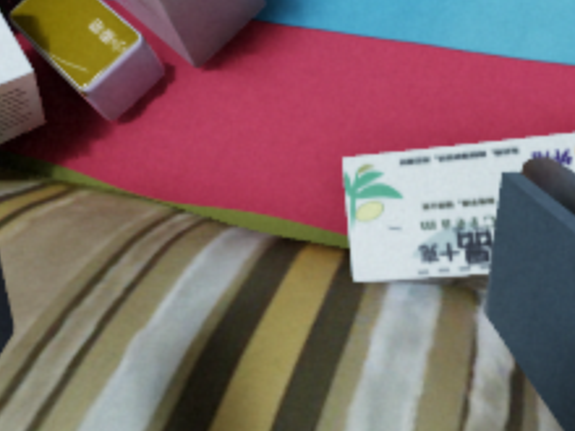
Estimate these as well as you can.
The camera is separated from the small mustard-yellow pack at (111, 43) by eighteen centimetres.
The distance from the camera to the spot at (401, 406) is twelve centimetres.
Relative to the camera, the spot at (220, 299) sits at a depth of thirteen centimetres.
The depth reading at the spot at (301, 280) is fourteen centimetres.
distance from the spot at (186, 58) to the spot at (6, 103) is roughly six centimetres
